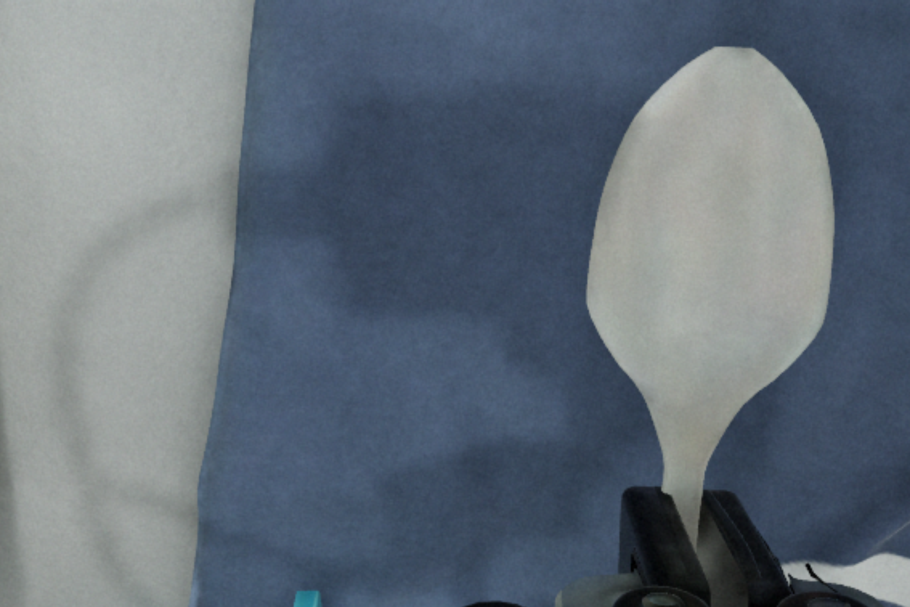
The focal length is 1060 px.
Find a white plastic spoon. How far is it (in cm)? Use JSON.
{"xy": [668, 249], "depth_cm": 14.1}
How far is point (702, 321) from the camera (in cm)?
14.4
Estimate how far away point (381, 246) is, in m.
0.218
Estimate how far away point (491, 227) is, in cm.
21.7
